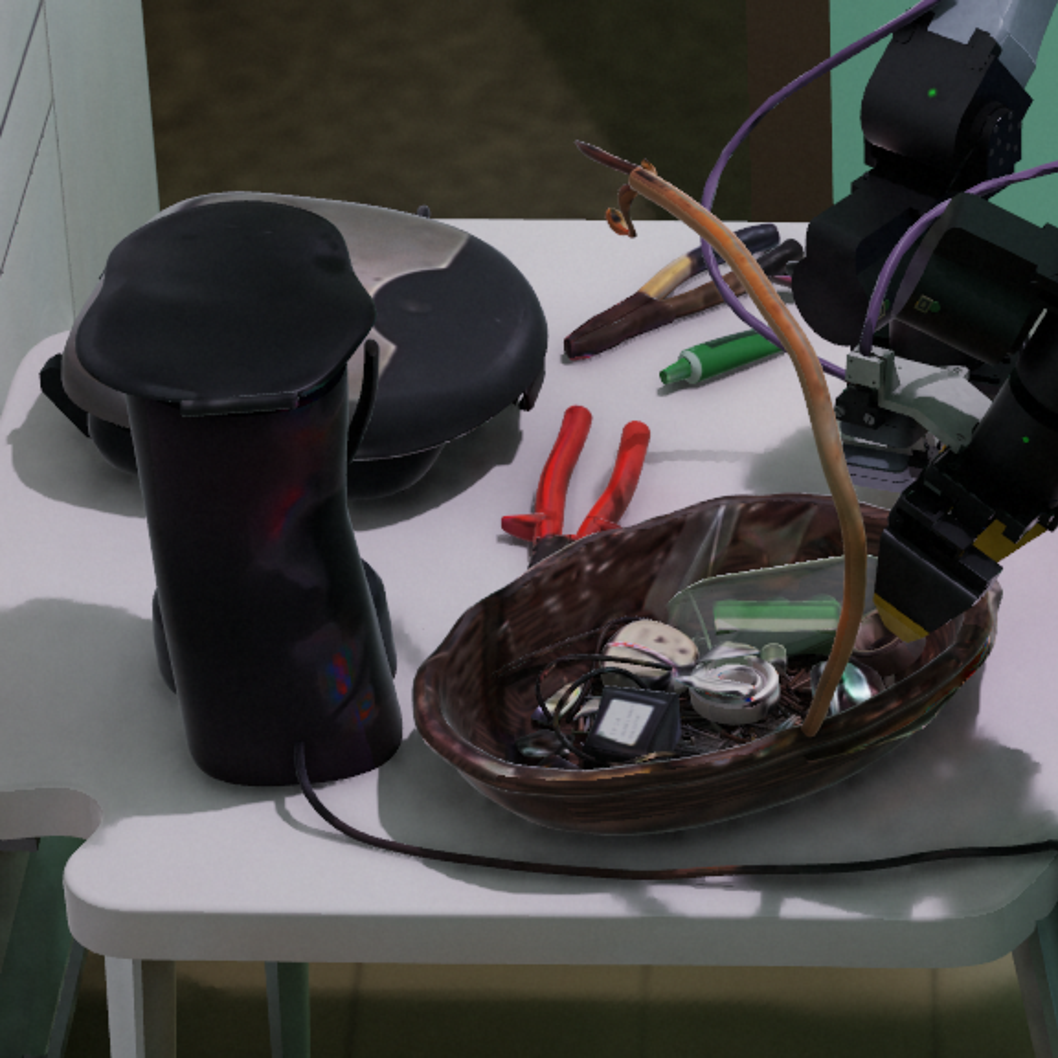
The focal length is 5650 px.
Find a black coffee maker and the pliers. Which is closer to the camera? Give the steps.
Black coffee maker: pixel (252, 315), depth ≈ 297.1 cm
Pliers: pixel (630, 318), depth ≈ 343.7 cm
Compare the depths: 297.1 < 343.7
Answer: black coffee maker
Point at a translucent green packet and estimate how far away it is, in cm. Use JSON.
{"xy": [770, 625], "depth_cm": 311.4}
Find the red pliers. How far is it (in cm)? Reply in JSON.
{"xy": [564, 456], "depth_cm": 330.2}
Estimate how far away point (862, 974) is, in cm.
410.6
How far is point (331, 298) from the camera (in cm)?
299.0
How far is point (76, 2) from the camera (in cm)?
382.8
